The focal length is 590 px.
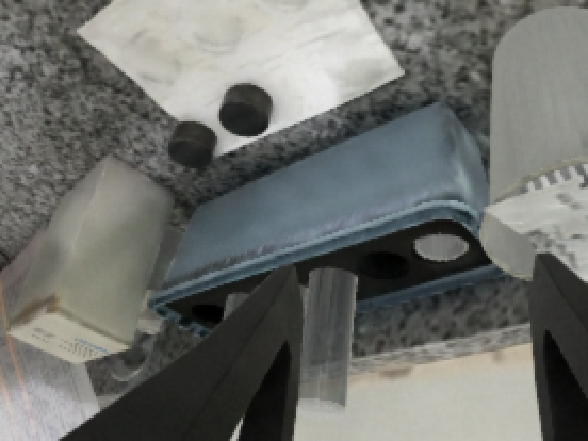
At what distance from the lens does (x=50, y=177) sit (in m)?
0.372

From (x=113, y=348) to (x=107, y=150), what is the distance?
114 mm

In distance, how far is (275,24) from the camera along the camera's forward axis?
0.244m

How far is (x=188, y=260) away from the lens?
1.084 feet

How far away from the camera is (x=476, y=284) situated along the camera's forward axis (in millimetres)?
267

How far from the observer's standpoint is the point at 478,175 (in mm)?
261

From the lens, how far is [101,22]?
0.254 meters

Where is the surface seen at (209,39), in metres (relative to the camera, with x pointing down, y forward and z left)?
(-0.081, 0.256, 0.039)

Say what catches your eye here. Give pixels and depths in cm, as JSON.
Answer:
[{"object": "white cardboard box", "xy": [103, 229], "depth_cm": 32.1}, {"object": "black cap", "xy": [243, 99], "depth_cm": 26.9}, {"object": "blue tube rack", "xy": [363, 231], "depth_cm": 23.8}]

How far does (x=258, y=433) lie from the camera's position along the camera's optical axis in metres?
0.101

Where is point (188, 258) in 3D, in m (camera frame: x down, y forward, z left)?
(0.022, 0.332, 0.060)

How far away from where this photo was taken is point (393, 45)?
24.8cm
